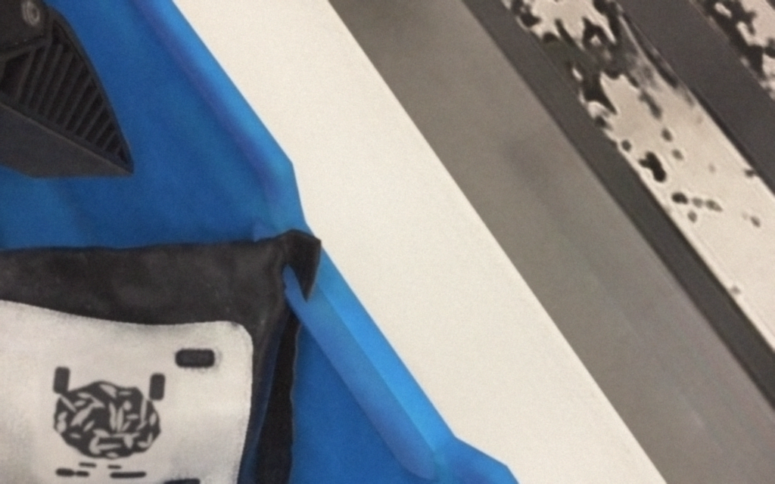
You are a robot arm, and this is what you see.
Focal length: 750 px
From the tips of the fingers, how far forward along the approach axis is the spot at pixel (369, 75)? Reply in plain English.
=> Looks like 5.5 in.
gripper axis vs the spot at pixel (150, 207): inside 0.7 in?
=> no
Aligning with the spot at pixel (287, 94). Lateral correction? Vertical correction? Reply in plain English.
=> Roughly 0.7 in to the right and 4.2 in up.
How far away along the pointing direction is the spot at pixel (287, 94) from the gripper fingertips? Reply in plain English.
=> Approx. 4.4 in.
You're trying to reach the spot at pixel (369, 75). Move left or right? Reply in plain English.
=> Looks like right.
Tool tip moves 2 in along its heading. Still short of the spot at pixel (150, 207) afterwards?
=> no
Which way, up or down in its own camera frame, should the end effector shift to point directly at the spot at pixel (369, 75)? Reply in plain English.
=> Needs to go up.
